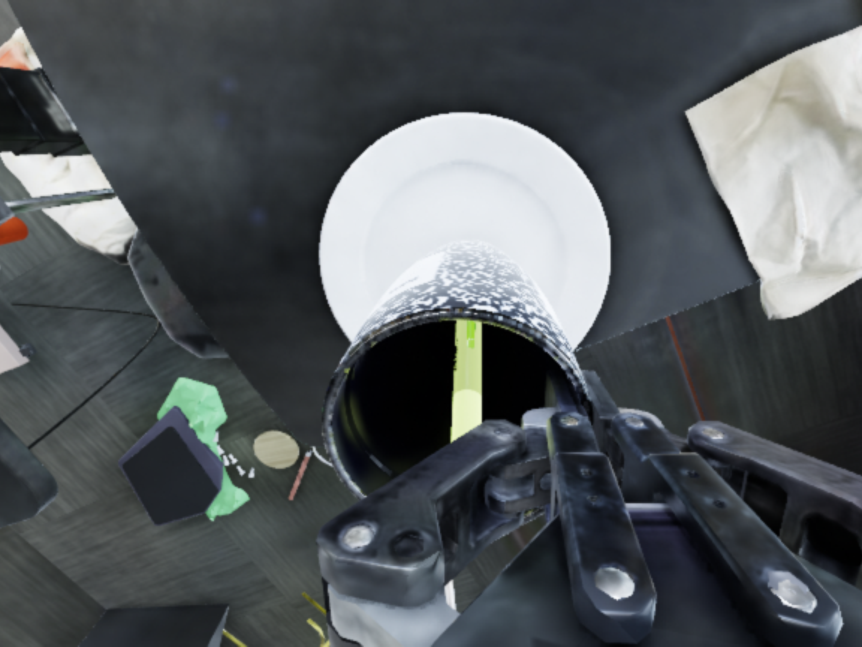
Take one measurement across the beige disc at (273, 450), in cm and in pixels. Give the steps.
Real size ≈ 12.4 cm
Opposite edges: (254, 450), (298, 450)
Size in the image = 298 − 254 = 44 px
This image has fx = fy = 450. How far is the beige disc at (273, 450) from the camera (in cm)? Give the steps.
Depth = focal length × real size / size in the image = 450 × 12.4 / 44 = 126.8 cm
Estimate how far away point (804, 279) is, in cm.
30.5
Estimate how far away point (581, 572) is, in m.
0.069
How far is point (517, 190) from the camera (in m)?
0.283
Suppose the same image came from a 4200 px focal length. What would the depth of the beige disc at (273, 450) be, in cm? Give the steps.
Depth = focal length × real size / size in the image = 4200 × 12.4 / 44 = 1183.6 cm
